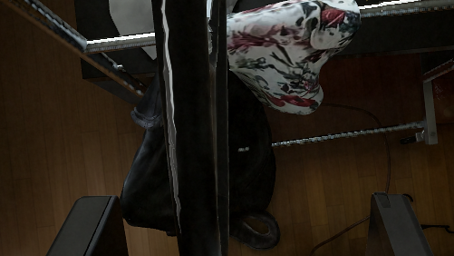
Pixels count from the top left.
Does pointing the jaws straight at the point at 226,106 require an upward or a downward shift in the gripper camera image?

Up

Straight-line distance, gripper fingertips to the point at 224,206, in m? Roughly is fine.

Approximately 0.01 meters

The point at 226,106: how far in front of the fingers, along the direction the hand points, in m? Roughly is fine.

Approximately 0.02 meters

